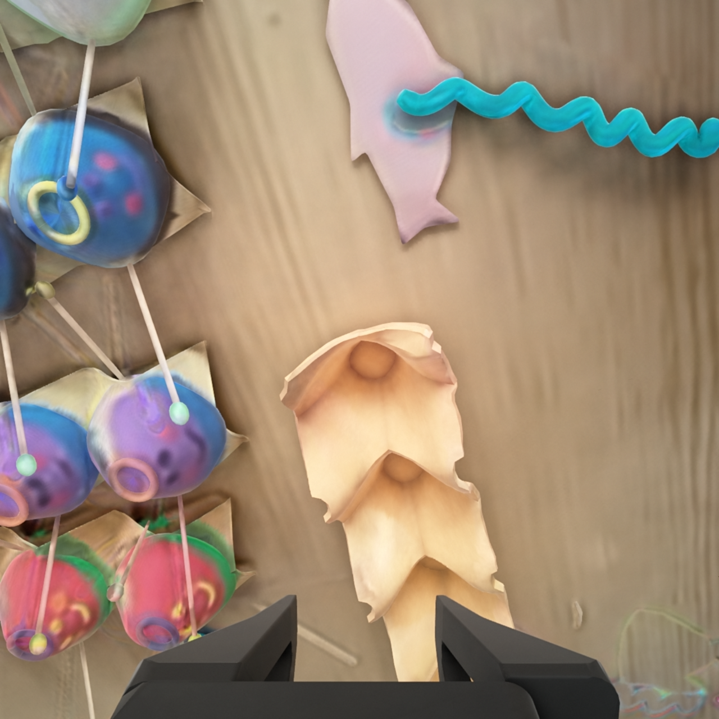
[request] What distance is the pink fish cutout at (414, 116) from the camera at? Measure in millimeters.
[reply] Approximately 196 millimeters
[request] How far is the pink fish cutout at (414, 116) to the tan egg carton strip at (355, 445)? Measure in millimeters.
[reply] Approximately 105 millimeters
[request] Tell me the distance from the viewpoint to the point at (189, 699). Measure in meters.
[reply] Approximately 0.111 meters
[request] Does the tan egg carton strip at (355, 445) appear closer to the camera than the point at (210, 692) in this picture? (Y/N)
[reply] N
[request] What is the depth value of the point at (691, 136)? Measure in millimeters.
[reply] Approximately 192 millimeters
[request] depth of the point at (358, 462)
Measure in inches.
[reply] Approximately 8.6 inches
